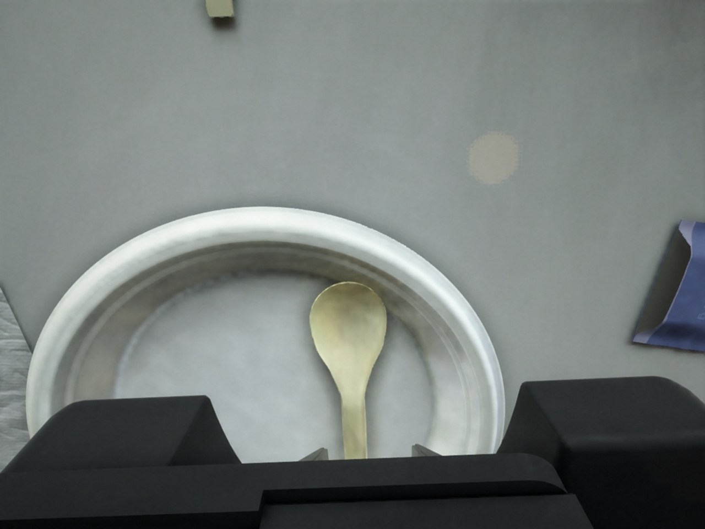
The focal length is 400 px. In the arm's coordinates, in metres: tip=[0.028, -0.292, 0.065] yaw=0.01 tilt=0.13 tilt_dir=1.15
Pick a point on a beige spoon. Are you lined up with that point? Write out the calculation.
Beige spoon: at (345, 349)
Where the gripper would land: (362, 390)
Error right in the picture ~ -0.007 m
Error up in the picture ~ 0.019 m
Picture right, in the arm's axes = (cos(yaw), sin(yaw)) = (cos(0.01), sin(0.01)) = (1.000, 0.010)
Picture up, in the arm's axes = (-sin(yaw), cos(yaw)) = (-0.010, 1.000)
Move = error right * picture right + error up * picture up = -0.007 * (1.000, 0.010) + 0.019 * (-0.010, 1.000) = (-0.007, 0.019) m
Target = tip + move = (0.028, -0.292) + (-0.007, 0.019) = (0.021, -0.273) m
Distance to move = sqrt((-0.007)**2 + 0.019**2) = 0.02025 m
Lined up (within 0.02 m)? 0.02025 >= 0.02, so no
